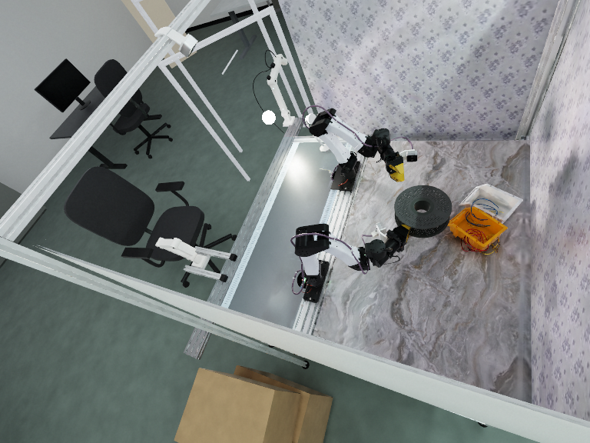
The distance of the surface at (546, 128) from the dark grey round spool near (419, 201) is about 546 millimetres.
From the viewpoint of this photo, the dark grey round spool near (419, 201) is 1120 millimetres away.
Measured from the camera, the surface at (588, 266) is 649 millimetres away.
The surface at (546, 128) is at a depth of 1099 millimetres.
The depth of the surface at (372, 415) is 1652 millimetres.
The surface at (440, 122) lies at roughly 1479 millimetres from the camera.
